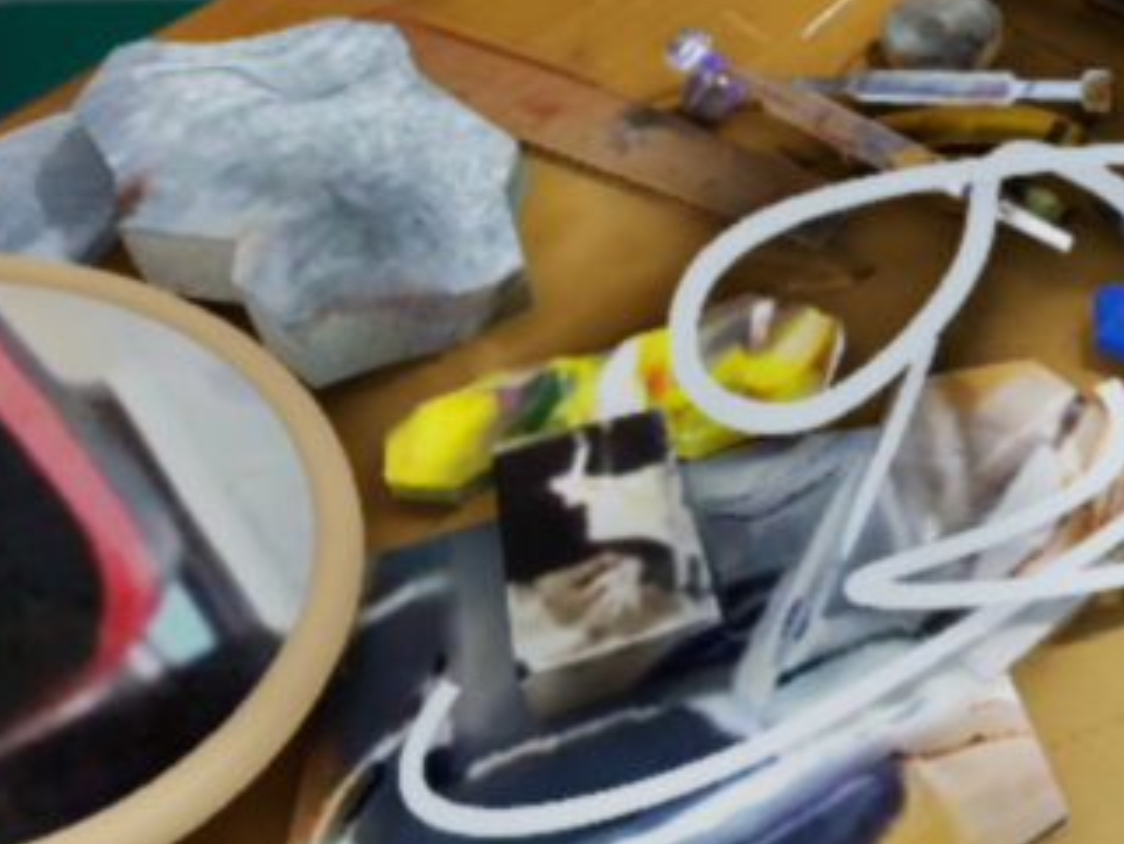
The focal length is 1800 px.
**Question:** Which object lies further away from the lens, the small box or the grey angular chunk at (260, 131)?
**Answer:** I think the grey angular chunk.

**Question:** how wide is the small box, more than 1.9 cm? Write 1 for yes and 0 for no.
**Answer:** 1

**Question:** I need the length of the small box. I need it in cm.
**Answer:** close to 5 cm

